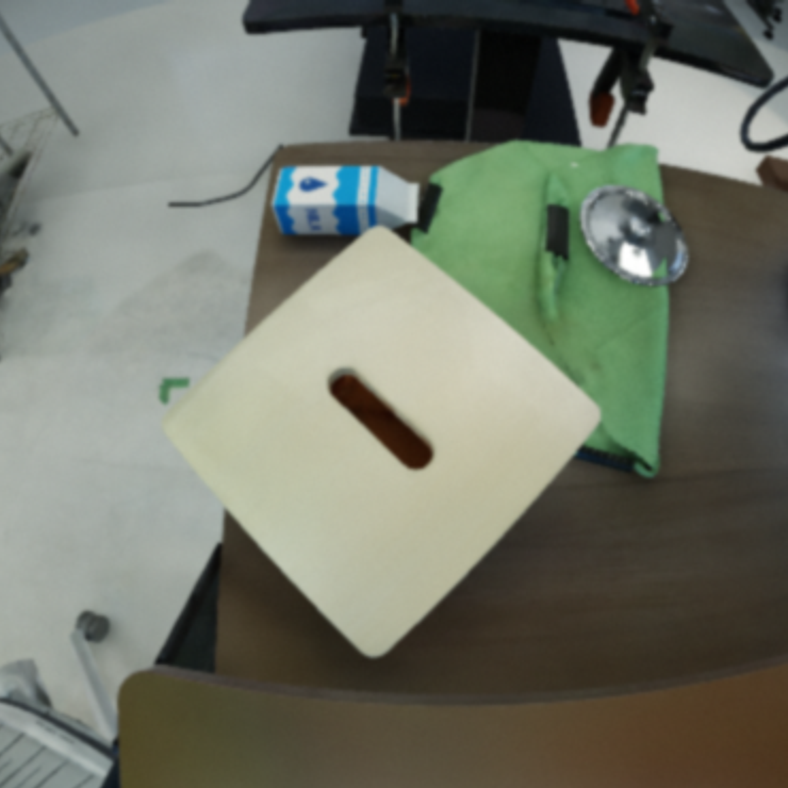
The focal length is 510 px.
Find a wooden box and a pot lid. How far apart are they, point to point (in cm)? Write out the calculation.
Wooden box: at (471, 380), depth ≈ 22.5 cm
Pot lid: at (616, 239), depth ≈ 35.1 cm
Difference in the image plane ≈ 19.3 cm
Depth difference = 35.1 − 22.5 = 12.6 cm
Straight-line distance = √(difference in the image plane² + depth difference²) = √(19.3² + 12.6²) = 23.0 cm
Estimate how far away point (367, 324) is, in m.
0.236
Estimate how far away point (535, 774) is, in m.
0.160
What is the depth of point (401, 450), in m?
0.256
